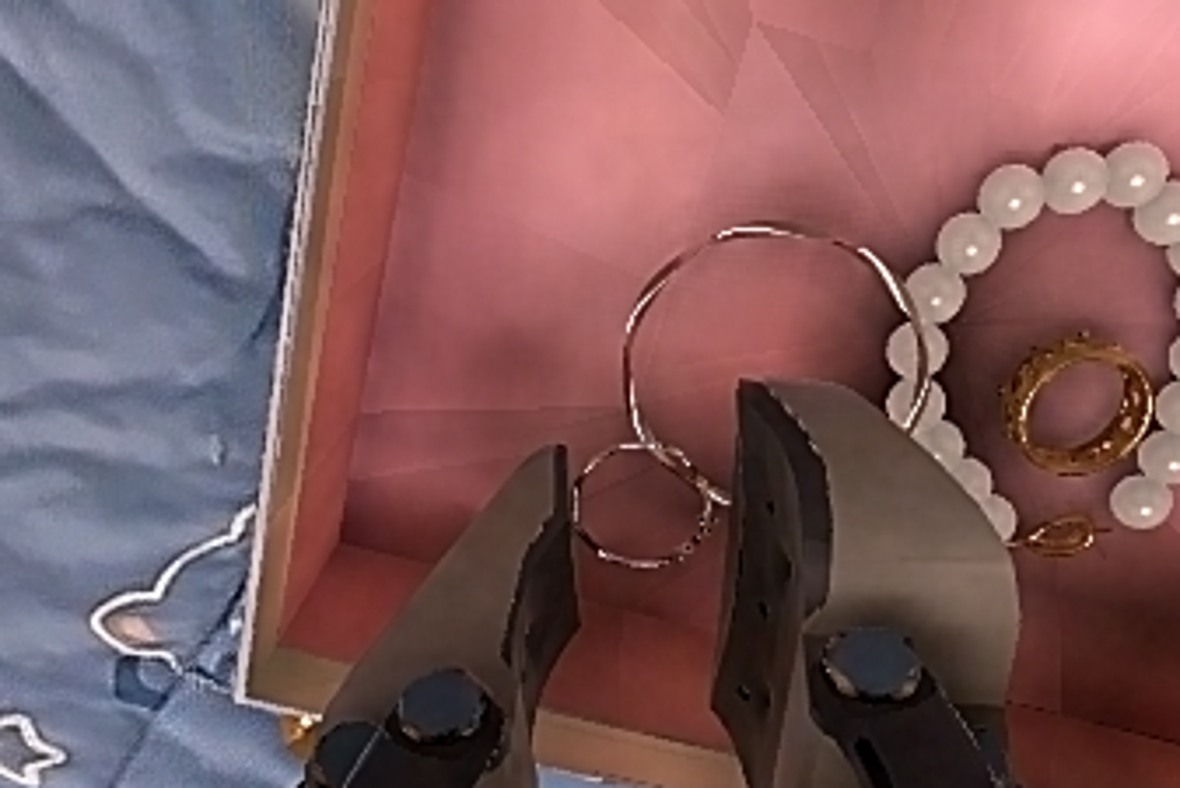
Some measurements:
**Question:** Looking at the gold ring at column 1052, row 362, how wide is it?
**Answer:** 1.0 inches

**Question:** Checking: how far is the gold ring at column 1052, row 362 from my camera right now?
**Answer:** 6.2 inches

